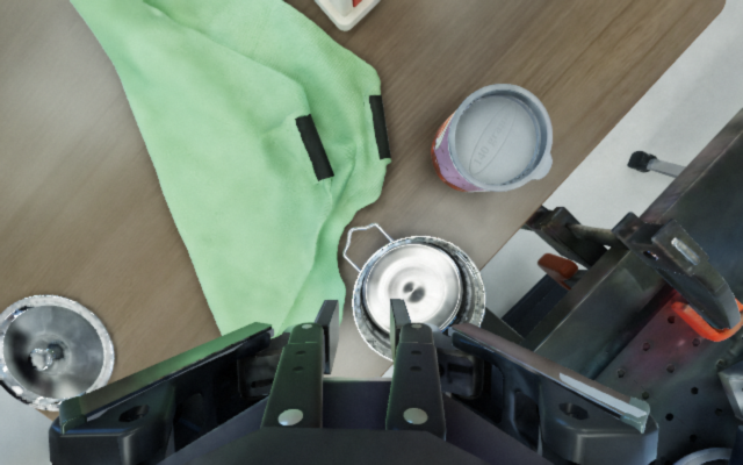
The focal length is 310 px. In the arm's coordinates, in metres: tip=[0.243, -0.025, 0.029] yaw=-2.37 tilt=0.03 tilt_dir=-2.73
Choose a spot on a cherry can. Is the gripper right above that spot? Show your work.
Cherry can: pixel (439, 145)
Spot straight below the gripper: (363, 276)
Offset right in the picture ≈ 0.054 m
Offset up in the picture ≈ 0.100 m
Picture right, in the arm's axes = (cos(yaw), sin(yaw)) = (cos(-2.37), sin(-2.37)) = (-0.717, -0.697)
Picture up, in the arm's axes = (-sin(yaw), cos(yaw)) = (0.697, -0.717)
Move = offset right × picture right + offset up × picture up = 0.054 × (-0.717, -0.697) + 0.100 × (0.697, -0.717) = (0.031, -0.109) m
Goal = tip + move = (0.243, -0.025) + (0.031, -0.109) = (0.274, -0.134) m
Length of the move = √(0.031² + (-0.109)²) = 0.113 m
Lined up (within 0.02 m)? 0.113 ≥ 0.02, so no
